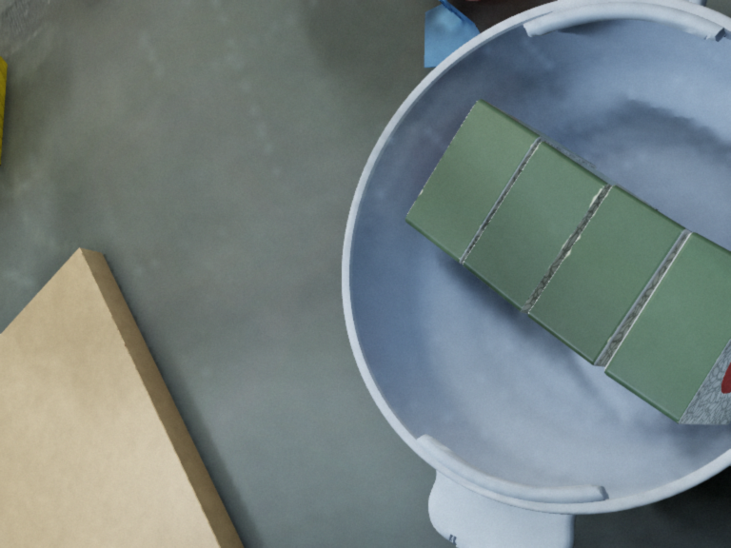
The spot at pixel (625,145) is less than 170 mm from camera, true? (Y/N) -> N
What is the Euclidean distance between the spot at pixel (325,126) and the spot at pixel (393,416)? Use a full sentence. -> Going straight from the spot at pixel (325,126) to the spot at pixel (393,416) covers 136 mm.
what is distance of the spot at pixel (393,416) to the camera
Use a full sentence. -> In camera coordinates, the spot at pixel (393,416) has a depth of 252 mm.
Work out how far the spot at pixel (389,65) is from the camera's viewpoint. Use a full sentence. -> Seen from the camera, the spot at pixel (389,65) lies at a depth of 343 mm.
